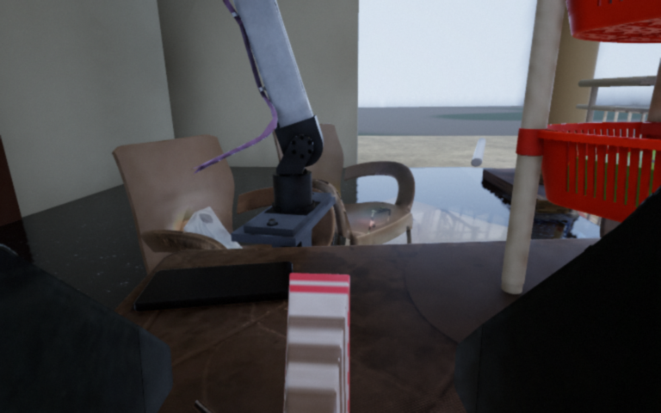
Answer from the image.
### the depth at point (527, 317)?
6.3 cm

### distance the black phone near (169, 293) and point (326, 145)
140.5 cm

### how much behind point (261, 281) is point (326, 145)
132.8 cm

